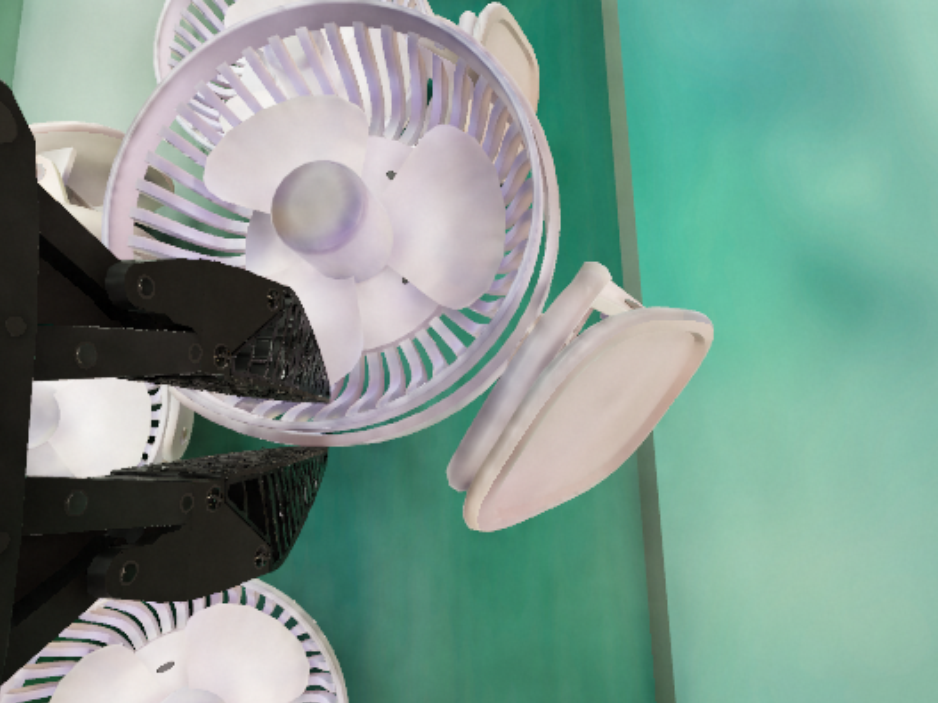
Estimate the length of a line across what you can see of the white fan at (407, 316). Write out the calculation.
Actual span: about 20.3 cm
Edge pixels: (192, 51), (560, 503)
Span in pixels = sqrt((560 - 192)^2 + (503 - 51)^2) = 583 px
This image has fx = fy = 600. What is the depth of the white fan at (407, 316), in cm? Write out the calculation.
Distance = focal length * actual span / span in pixels = 600 * 20.3 / 583 = 20.9 cm
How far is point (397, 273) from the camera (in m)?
0.22
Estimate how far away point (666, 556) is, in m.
0.37
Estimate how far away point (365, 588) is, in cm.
33.2
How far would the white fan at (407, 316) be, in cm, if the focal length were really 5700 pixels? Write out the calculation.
Distance = focal length * actual span / span in pixels = 5700 * 20.3 / 583 = 198.5 cm
